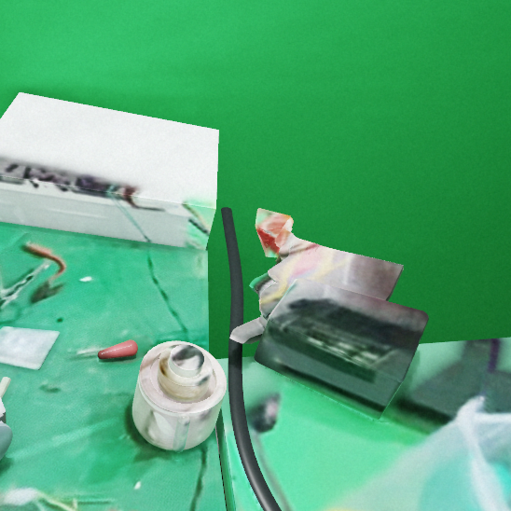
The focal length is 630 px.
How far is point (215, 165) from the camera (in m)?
0.698
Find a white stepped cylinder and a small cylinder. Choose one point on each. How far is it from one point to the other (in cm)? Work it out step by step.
White stepped cylinder: at (153, 423), depth ≈ 48.1 cm
Small cylinder: at (190, 383), depth ≈ 46.5 cm
Gap in the image plane ≈ 4.6 cm
Depth gap = 48.1 − 46.5 = 1.6 cm
Straight-line distance = √(gap in the image plane² + depth gap²) = √(4.6² + 1.6²) = 4.9 cm
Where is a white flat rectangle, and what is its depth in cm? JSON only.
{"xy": [9, 340], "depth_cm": 53.7}
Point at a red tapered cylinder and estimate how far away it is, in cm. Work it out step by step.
Pixel: (107, 352)
Edges: (98, 351), (137, 347)
Span in the image = √((137 − 98)² + (351 − 347)²) = 39 px
Real span ≈ 3.3 cm
Distance = focal length × real span ÷ span in the image = 630 × 3.3 ÷ 39 = 53.3 cm
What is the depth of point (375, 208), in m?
1.018
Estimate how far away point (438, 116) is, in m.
0.918
